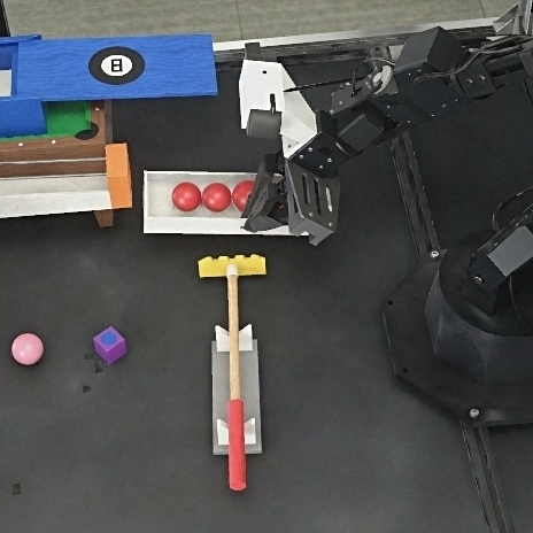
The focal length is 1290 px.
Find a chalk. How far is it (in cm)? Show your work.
Position in the image: (110, 340)
Endpoints: (98, 334), (120, 356)
Size in pixels = √((120 − 98)² + (356 − 334)²) = 31 px
True size ≈ 3.0 cm
Depth = focal length × true size ÷ size in pixels = 1290 × 3.0 ÷ 31 = 124.8 cm
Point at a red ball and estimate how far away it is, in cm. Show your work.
Position in the image: (215, 200)
Endpoints: (217, 182), (217, 212)
Size in pixels = 212 − 182 = 30 px
True size ≈ 2.9 cm
Depth = focal length × true size ÷ size in pixels = 1290 × 2.9 ÷ 30 = 124.7 cm
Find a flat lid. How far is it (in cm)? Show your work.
Position in the image: (38, 75)
Endpoints: (18, 71), (214, 64)
Size in pixels = √((214 − 18)² + (71 − 64)²) = 196 px
True size ≈ 19.3 cm
Depth = focal length × true size ÷ size in pixels = 1290 × 19.3 ÷ 196 = 127.0 cm
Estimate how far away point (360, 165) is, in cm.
140.1
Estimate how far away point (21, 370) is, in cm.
125.1
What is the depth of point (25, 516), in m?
1.15
